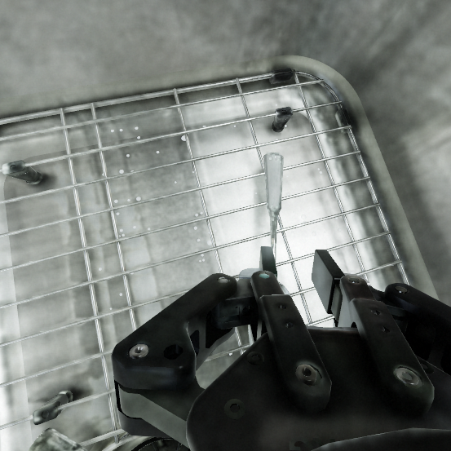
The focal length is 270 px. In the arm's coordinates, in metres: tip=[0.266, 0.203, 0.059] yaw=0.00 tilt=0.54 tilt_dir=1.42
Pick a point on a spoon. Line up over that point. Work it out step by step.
Spoon: pixel (274, 203)
Where the gripper would land: (275, 266)
Offset right in the image: about -0.002 m
Offset up in the image: about 0.053 m
Image right, in the arm's axes = (cos(yaw), sin(yaw)) = (cos(0.00), sin(0.00)) = (1.000, 0.000)
Image up, in the arm's axes = (-sin(yaw), cos(yaw)) = (0.000, 1.000)
Move = offset right * image right + offset up * image up = -0.002 * (1.000, 0.000) + 0.053 * (0.000, 1.000) = (-0.002, 0.053) m
Target = tip + move = (0.266, 0.203) + (-0.002, 0.053) = (0.264, 0.256) m
Distance to move = sqrt((-0.002)^2 + 0.053^2) = 0.053 m
Lined up already (within 0.02 m)? 0.053 >= 0.02, so no
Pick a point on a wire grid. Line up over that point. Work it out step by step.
Wire grid: pixel (9, 168)
Where the gripper would land: (275, 266)
Offset right in the image: about -0.220 m
Offset up in the image: about 0.065 m
Image right, in the arm's axes = (cos(yaw), sin(yaw)) = (cos(0.00), sin(0.00)) = (1.000, 0.000)
Image up, in the arm's axes = (-sin(yaw), cos(yaw)) = (0.000, 1.000)
Move = offset right * image right + offset up * image up = -0.220 * (1.000, 0.000) + 0.065 * (0.000, 1.000) = (-0.220, 0.065) m
Target = tip + move = (0.266, 0.203) + (-0.220, 0.065) = (0.046, 0.268) m
Distance to move = sqrt((-0.220)^2 + 0.065^2) = 0.229 m
Lined up already (within 0.02 m)? 0.229 >= 0.02, so no
